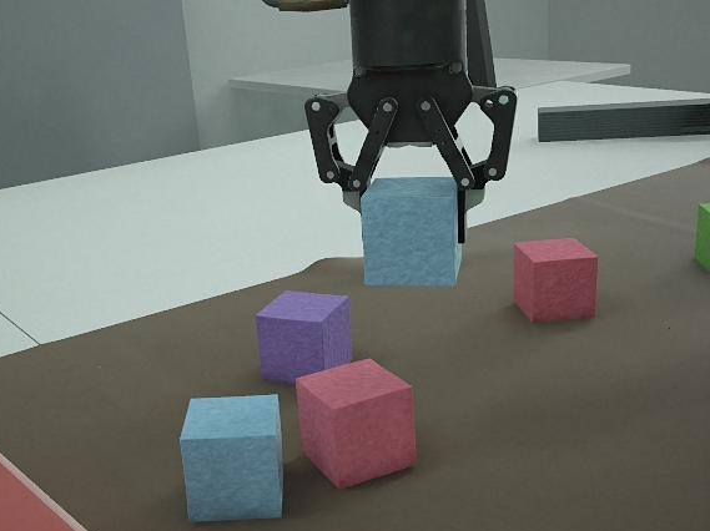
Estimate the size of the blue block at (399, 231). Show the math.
Physical size ~ 6.3 cm
Opposite edges: (362, 231), (457, 231)
Apparent size = 457 - 362 = 95 px
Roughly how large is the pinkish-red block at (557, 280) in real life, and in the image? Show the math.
Physical size ~ 8.2 cm
Opposite edges: (514, 280), (596, 280)
Apparent size = 596 - 514 = 82 px
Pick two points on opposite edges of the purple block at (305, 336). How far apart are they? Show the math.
Physical size ~ 8.4 cm
Opposite edges: (258, 339), (350, 334)
Apparent size = sqrt((350 - 258)**2 + (339 - 334)**2) = 92 px
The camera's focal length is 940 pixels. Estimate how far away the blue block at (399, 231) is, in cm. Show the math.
Distance from the camera = focal length * physical size / apparent size = 940 * 6.3 / 95 = 62.3 cm
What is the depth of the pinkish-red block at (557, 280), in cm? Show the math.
Distance from the camera = focal length * physical size / apparent size = 940 * 8.2 / 82 = 94.0 cm
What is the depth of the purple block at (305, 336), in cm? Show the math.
Distance from the camera = focal length * physical size / apparent size = 940 * 8.4 / 92 = 85.8 cm
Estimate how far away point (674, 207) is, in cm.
123.1
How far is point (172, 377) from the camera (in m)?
0.85
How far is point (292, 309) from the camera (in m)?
0.81
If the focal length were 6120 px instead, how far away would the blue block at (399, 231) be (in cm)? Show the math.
Distance from the camera = focal length * physical size / apparent size = 6120 * 6.3 / 95 = 405.9 cm
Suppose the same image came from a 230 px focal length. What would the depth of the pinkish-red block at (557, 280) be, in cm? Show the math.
Distance from the camera = focal length * physical size / apparent size = 230 * 8.2 / 82 = 23.0 cm
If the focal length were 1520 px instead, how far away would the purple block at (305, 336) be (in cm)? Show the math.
Distance from the camera = focal length * physical size / apparent size = 1520 * 8.4 / 92 = 138.8 cm
